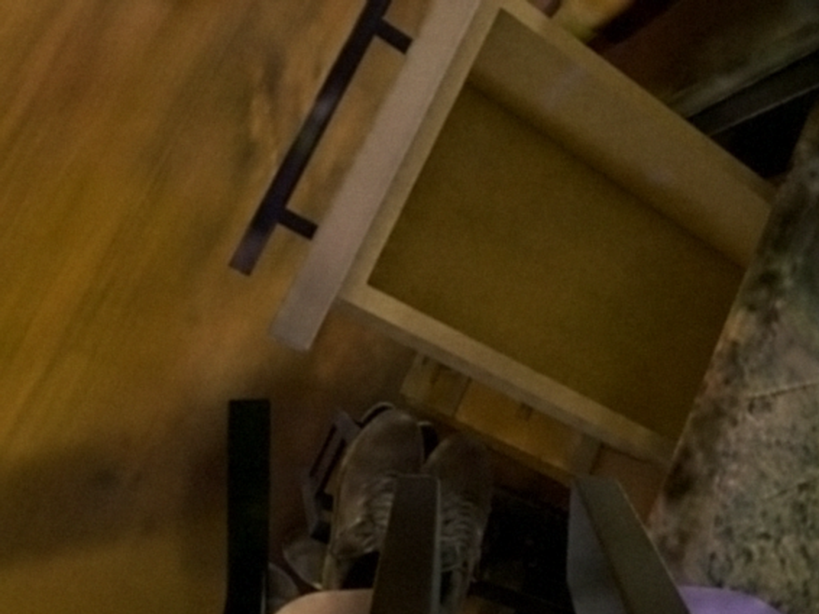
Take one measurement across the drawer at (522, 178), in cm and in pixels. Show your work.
Physical span ≈ 18.6 cm
Endpoints: (448, 366), (578, 40)
Span in the image = √((578 - 448)² + (366 - 40)²) = 351 px
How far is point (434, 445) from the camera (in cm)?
108.3
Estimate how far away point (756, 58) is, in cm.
31.6
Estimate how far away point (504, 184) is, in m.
0.367
